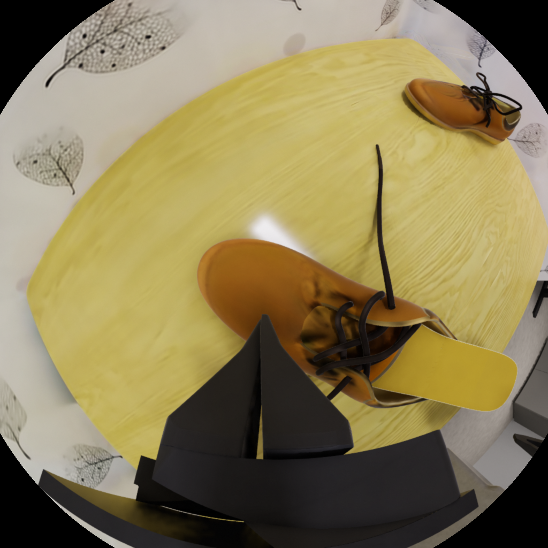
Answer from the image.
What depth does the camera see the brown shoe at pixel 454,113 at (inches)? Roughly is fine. The camera sees the brown shoe at pixel 454,113 at a depth of 7 in.
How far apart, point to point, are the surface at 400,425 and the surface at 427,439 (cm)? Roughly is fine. The Euclidean distance from the surface at 400,425 to the surface at 427,439 measures 27 cm.
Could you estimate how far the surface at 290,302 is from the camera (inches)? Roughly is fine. From where the picture was taken, the surface at 290,302 is about 6 in away.
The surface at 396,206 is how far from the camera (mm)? The distance from the camera to the surface at 396,206 is 211 mm.
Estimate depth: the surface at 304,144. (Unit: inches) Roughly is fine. The camera is separated from the surface at 304,144 by 8 in.
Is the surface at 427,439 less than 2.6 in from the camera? yes
